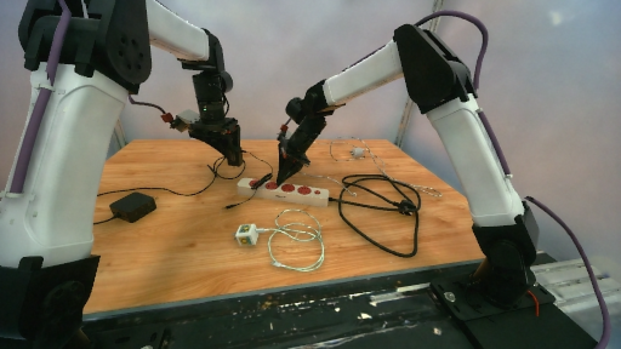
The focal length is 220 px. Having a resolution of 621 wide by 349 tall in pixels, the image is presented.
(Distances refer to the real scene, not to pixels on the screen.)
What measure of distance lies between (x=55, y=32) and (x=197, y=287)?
0.366 metres

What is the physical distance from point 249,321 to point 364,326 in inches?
6.80

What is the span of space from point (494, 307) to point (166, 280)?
21.17 inches

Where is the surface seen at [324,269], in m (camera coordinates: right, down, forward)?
(0.026, 0.180, 0.417)

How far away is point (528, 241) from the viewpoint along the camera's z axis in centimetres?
29.9

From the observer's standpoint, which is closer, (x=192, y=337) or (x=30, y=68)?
(x=30, y=68)

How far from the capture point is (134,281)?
14.52 inches

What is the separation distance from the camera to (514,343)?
31.0 cm

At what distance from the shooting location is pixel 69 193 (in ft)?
0.719

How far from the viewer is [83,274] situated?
0.230 m

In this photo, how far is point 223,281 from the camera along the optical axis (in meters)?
0.381

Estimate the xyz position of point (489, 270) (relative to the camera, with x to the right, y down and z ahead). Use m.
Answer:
(0.285, 0.153, 0.351)

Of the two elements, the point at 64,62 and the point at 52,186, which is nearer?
the point at 52,186

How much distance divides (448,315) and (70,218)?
20.20 inches

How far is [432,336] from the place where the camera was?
12.81 inches

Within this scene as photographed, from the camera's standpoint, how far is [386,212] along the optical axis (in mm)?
585

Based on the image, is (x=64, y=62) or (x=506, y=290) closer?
(x=64, y=62)
